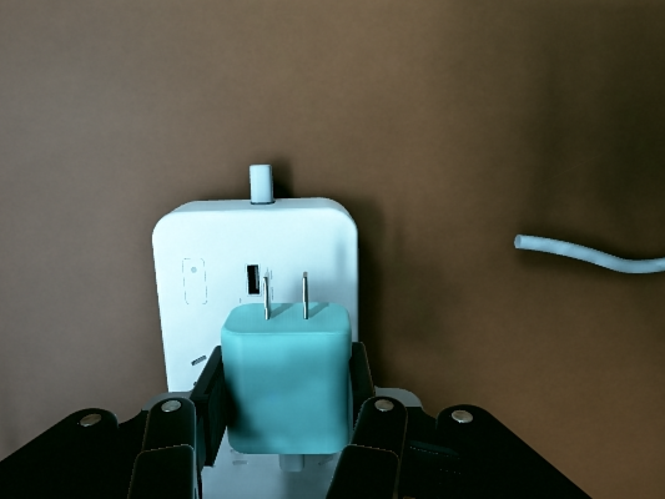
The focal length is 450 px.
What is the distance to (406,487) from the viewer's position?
11.2 cm

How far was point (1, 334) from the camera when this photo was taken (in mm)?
220

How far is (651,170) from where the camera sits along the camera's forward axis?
219 millimetres

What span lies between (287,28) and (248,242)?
95 mm

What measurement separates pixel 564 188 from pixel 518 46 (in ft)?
0.226

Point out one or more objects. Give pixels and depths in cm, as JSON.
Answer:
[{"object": "power strip cord", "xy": [620, 263], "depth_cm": 21.8}, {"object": "light teal phone charger", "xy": [307, 349], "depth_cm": 13.8}]

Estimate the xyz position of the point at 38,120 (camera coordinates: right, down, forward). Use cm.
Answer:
(-13.3, -5.9, 19.8)

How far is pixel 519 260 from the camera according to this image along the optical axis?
22.6 centimetres

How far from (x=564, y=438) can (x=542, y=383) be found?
36 millimetres

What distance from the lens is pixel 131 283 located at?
0.218m

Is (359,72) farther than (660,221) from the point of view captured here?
No

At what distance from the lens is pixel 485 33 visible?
0.661 feet

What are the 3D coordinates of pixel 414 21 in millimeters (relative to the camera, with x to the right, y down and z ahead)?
(36, -99, 199)

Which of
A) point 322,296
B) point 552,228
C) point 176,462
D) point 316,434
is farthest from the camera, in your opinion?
point 552,228

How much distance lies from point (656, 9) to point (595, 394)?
18.6 centimetres

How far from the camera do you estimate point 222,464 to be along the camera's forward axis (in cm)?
21.4

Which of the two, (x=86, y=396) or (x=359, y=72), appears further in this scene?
(x=86, y=396)

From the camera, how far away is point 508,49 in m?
0.204
